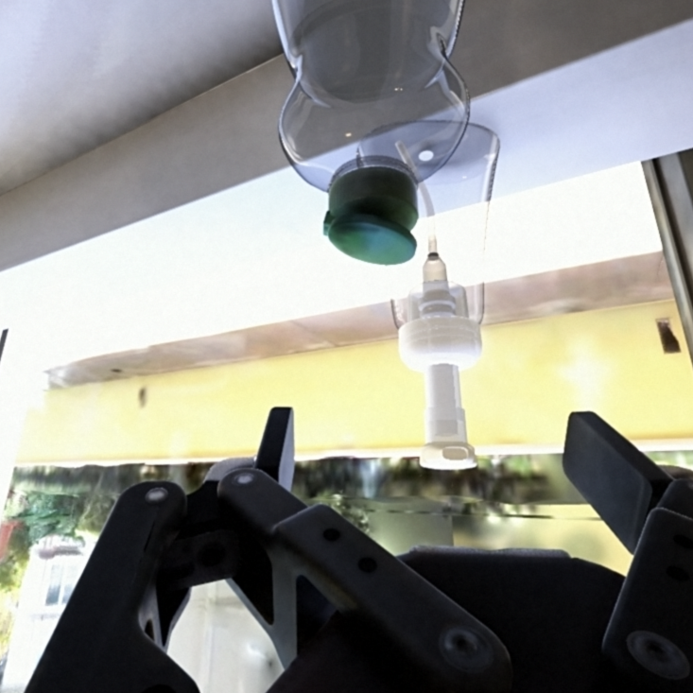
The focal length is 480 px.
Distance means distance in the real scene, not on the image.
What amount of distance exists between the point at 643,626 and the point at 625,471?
6.3cm

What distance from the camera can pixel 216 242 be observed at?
0.392 meters

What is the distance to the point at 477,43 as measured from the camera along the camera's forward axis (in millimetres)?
262

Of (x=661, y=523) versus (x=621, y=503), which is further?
(x=621, y=503)

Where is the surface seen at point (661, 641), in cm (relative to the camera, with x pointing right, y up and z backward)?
(4.2, -3.9, -7.0)

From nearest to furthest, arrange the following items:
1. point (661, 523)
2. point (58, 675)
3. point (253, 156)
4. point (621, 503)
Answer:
point (58, 675) < point (661, 523) < point (621, 503) < point (253, 156)

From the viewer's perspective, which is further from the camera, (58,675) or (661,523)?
(661,523)

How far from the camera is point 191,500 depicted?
0.109 metres

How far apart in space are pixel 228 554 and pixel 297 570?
0.027 meters

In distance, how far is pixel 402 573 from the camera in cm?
7.9

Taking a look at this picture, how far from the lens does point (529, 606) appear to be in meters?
0.083

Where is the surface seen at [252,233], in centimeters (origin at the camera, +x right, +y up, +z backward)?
(-7.7, 9.2, -37.9)

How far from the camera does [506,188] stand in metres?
0.329

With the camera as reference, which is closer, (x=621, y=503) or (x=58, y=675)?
(x=58, y=675)

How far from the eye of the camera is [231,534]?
0.105 meters

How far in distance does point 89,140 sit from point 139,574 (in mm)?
450

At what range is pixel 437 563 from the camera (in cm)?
9.1

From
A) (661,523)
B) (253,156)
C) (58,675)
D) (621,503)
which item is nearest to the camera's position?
(58,675)

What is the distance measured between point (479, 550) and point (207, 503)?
58 millimetres

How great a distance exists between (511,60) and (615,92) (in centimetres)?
5.6

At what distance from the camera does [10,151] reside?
1.398 ft

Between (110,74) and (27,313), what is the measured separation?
32.5 cm

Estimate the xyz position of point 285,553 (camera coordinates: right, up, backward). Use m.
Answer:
(-0.011, -0.037, -0.088)
